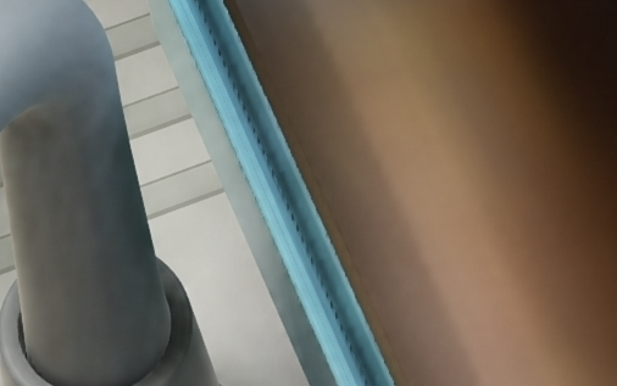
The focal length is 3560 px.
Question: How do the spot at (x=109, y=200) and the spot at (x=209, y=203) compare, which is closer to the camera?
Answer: The spot at (x=109, y=200) is nearer the lens.

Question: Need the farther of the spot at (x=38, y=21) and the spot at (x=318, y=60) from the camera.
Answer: It's the spot at (x=318, y=60).

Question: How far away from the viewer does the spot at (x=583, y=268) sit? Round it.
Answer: 0.59 m or so.

